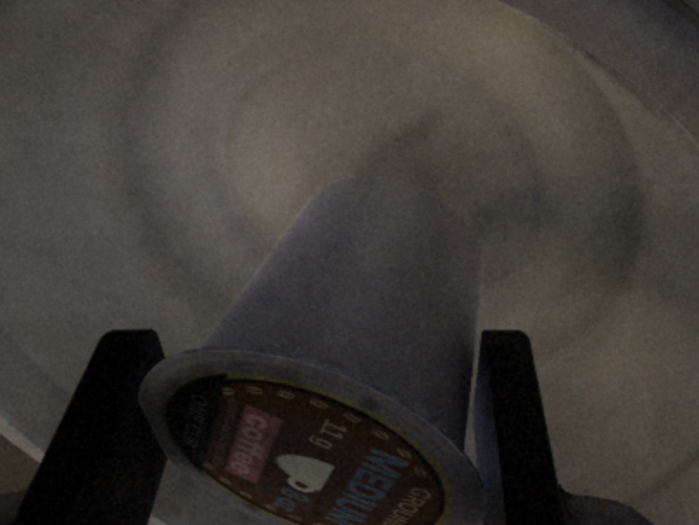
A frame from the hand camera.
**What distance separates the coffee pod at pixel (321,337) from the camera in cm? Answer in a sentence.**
The depth of the coffee pod at pixel (321,337) is 8.7 centimeters.

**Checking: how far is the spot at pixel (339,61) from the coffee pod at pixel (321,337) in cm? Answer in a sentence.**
The direct distance between the spot at pixel (339,61) and the coffee pod at pixel (321,337) works out to 6.6 centimeters.

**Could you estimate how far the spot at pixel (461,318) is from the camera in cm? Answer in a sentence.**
The spot at pixel (461,318) has a depth from the camera of 10.2 centimeters.

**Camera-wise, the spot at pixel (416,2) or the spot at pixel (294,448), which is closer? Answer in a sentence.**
Of the spot at pixel (416,2) and the spot at pixel (294,448), nearest the camera position is the spot at pixel (294,448).

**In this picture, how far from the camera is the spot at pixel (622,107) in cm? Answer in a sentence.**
Looking through the camera, the spot at pixel (622,107) is about 10.2 centimeters away.

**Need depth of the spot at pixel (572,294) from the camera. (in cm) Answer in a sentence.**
The camera is separated from the spot at pixel (572,294) by 15.0 centimeters.

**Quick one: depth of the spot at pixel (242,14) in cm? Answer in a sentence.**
The estimated depth of the spot at pixel (242,14) from the camera is 12.4 centimeters.

